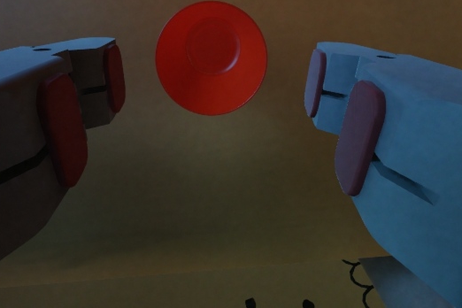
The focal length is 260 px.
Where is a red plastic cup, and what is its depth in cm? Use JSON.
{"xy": [202, 53], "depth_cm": 25.6}
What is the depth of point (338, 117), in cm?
11.1
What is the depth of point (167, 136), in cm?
29.8
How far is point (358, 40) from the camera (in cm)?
25.1
